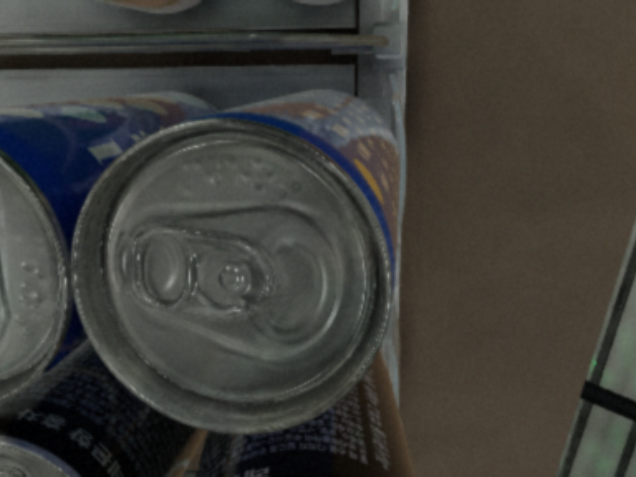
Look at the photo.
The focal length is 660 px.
Prompt: Depth order question: does the blue beverage can @ (236, 318) come after the spot at pixel (35, 17) going away from the camera?
Response: No

Prompt: Depth order question: does the spot at pixel (131, 72) come after the spot at pixel (98, 466) going away from the camera?
Response: Yes

Prompt: Depth order question: does the spot at pixel (27, 207) come after the spot at pixel (457, 398) going away from the camera?
Response: No

Prompt: What's the z-distance of the spot at pixel (590, 252) from the camera (inches)? No need to be exact.
Response: Around 9 inches.

Prompt: Does the spot at pixel (568, 269) fall at a range of less than 20 inches from the camera?
Response: Yes

